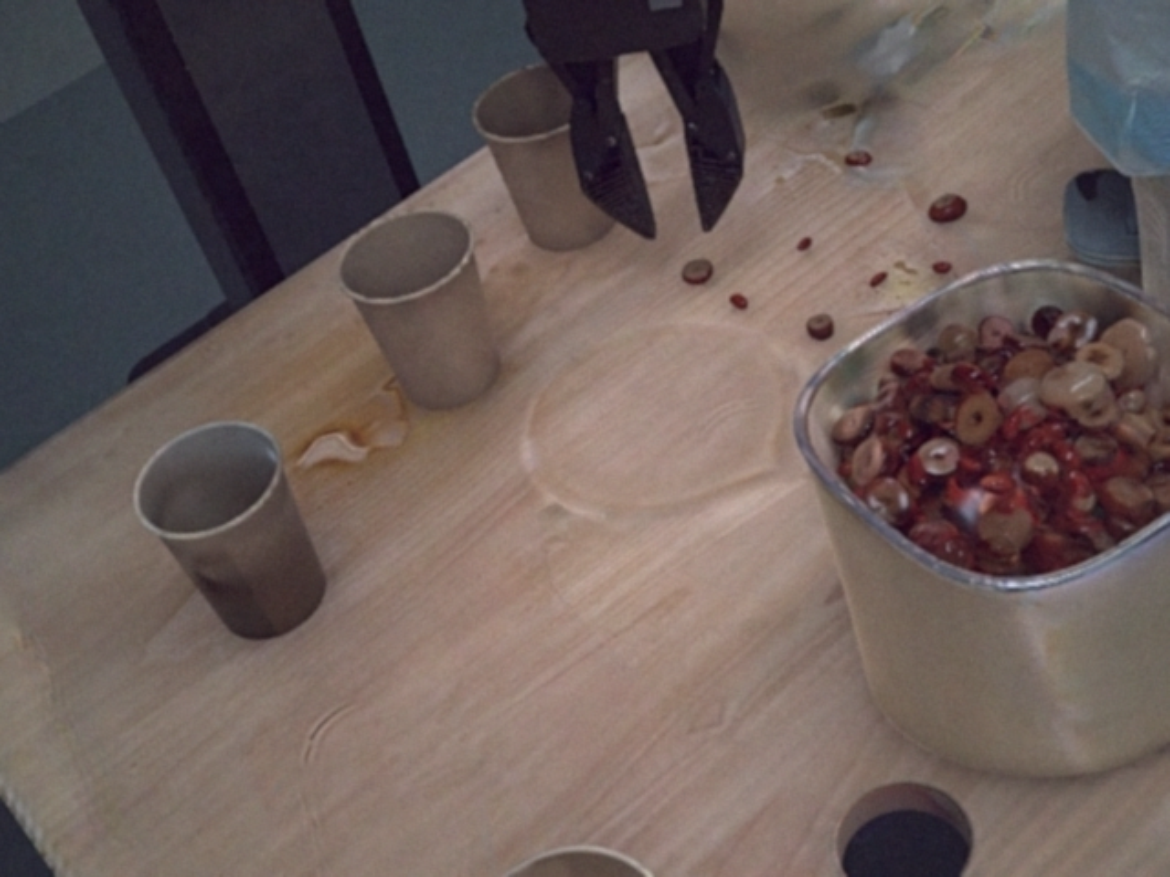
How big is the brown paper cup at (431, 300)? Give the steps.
Real size ≈ 10.2 cm
Endpoints: (382, 219), (487, 390)
Apparent size = √((487 - 382)² + (390 - 219)²) = 201 px
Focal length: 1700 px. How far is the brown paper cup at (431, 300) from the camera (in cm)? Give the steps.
Distance = focal length · real size / apparent size = 1700 · 10.2 / 201 = 86.3 cm
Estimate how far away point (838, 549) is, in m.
0.631
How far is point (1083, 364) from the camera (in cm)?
58.7
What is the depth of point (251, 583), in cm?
75.8
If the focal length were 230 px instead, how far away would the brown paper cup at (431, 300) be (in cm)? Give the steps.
Distance = focal length · real size / apparent size = 230 · 10.2 / 201 = 11.7 cm
